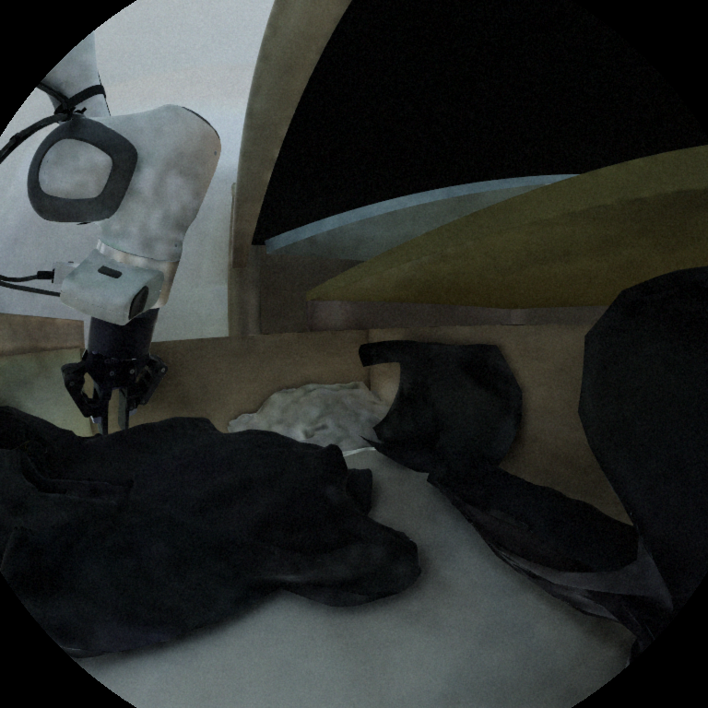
How far off is the black clothing at 151,552 from whoever took this picture, in centimetres? 9.4
How far off is the surface at 553,233 from whoever took this picture, in centimetres? 10.7
How far off is the surface at 183,168 from whoever took this picture, in centimetres? 16.4
How far off is the surface at 486,465 from whoever took this picture, in centimetres? 19.8
How far off is the surface at 477,172 from whoever took this picture, in centimetres? 25.7
How far off is the surface at 95,488 from whoever took this picture, in centimetres? 11.6
dist the surface at 354,223 to the black clothing at 151,552, in centimetres? 42.8
